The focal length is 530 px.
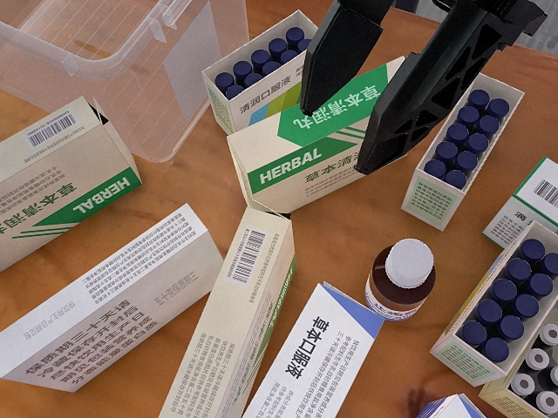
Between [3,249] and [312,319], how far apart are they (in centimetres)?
26.4

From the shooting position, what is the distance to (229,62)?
44.2cm

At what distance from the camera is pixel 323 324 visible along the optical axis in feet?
1.087

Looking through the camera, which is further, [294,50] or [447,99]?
[294,50]

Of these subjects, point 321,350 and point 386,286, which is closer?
point 321,350

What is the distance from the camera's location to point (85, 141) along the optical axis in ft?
1.273

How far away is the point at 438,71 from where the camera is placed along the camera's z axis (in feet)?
0.648

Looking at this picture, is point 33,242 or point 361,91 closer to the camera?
point 361,91

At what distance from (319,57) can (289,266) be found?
0.190 metres

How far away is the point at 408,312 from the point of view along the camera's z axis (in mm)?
377

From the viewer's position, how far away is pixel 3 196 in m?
0.381

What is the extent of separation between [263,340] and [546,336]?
0.631 feet

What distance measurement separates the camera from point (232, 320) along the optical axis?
321 millimetres

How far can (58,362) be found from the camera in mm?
348

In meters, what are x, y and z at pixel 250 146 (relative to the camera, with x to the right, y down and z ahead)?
(-0.020, -0.043, 0.369)

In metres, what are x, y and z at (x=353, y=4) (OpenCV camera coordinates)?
(0.035, -0.095, 0.246)

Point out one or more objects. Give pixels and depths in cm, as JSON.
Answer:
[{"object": "cream medicine box", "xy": [258, 253], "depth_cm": 33.7}, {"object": "white box", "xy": [324, 373], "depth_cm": 32.0}]

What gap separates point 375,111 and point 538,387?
0.867 ft
